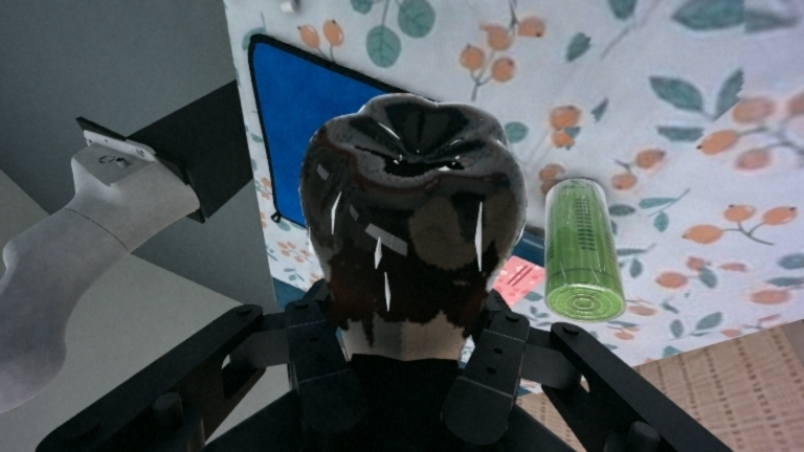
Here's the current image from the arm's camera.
(1) Is the target, the green cylinder located at (577, 244), left or right of where the fingers are? Tell me briefly.
Solution: Right.
(2) Advance the TCP 6 cm along its approach direction: would it remain short of the green cylinder located at (577, 244)?
Solution: yep
